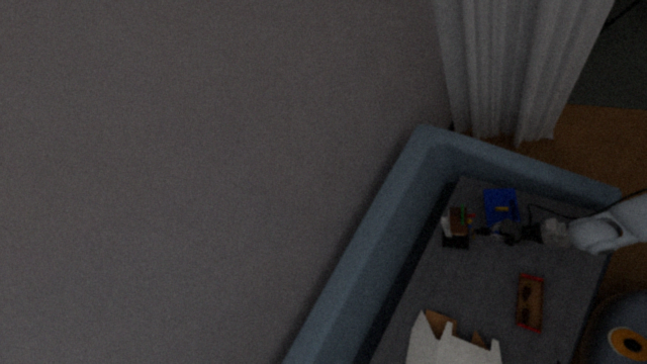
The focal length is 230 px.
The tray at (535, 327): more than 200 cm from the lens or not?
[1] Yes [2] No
[2] No
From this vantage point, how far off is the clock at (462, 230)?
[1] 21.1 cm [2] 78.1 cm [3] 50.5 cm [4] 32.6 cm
[2] 78.1 cm
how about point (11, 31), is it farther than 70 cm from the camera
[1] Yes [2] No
[2] No
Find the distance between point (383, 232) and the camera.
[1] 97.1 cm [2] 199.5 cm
[1] 97.1 cm
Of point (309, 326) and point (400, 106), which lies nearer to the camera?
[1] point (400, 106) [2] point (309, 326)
[2] point (309, 326)
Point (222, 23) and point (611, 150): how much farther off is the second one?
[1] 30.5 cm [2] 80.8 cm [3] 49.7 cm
[2] 80.8 cm
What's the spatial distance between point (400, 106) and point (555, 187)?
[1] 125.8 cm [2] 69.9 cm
[2] 69.9 cm
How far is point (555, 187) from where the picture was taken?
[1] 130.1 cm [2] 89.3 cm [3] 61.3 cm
[2] 89.3 cm
